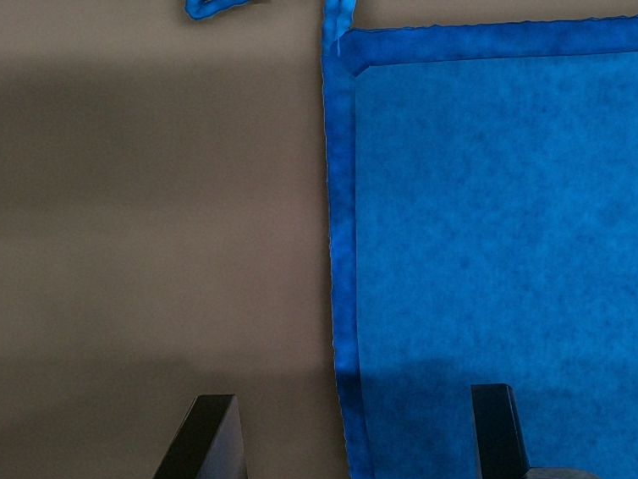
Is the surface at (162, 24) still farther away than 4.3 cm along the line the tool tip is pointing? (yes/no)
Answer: no
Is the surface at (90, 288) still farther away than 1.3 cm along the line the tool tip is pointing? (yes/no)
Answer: yes
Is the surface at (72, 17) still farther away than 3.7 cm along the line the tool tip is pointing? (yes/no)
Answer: no
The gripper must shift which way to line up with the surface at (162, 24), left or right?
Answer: left
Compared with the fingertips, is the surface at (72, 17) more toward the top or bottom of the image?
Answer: top
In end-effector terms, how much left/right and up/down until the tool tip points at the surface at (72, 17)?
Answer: left 5.4 cm; up 7.3 cm
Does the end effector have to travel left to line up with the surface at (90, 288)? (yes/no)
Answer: yes
